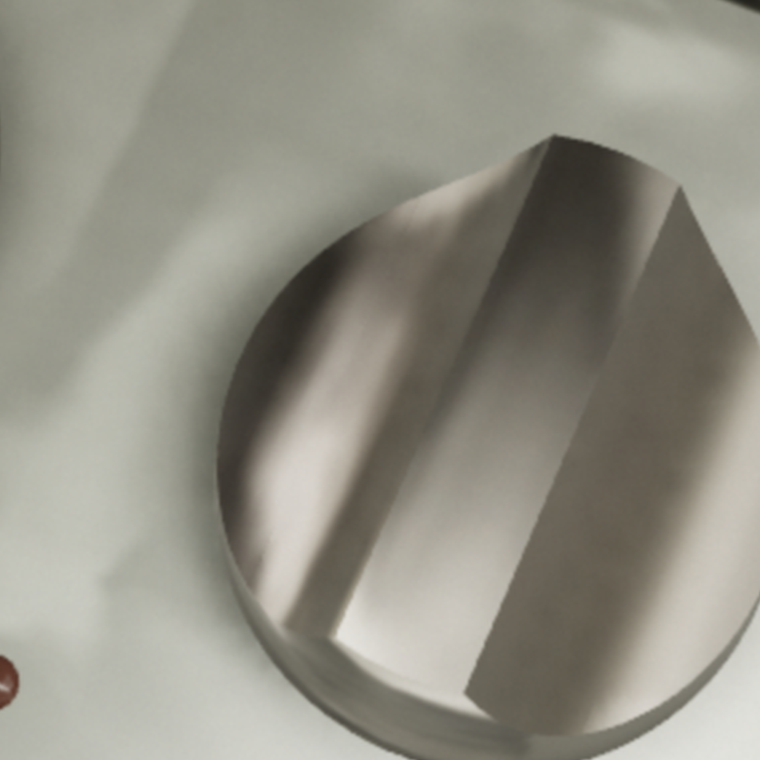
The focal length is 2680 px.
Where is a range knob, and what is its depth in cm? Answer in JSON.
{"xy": [483, 512], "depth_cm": 19.9}
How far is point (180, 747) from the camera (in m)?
0.237
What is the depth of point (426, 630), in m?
0.198
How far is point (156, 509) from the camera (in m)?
0.242
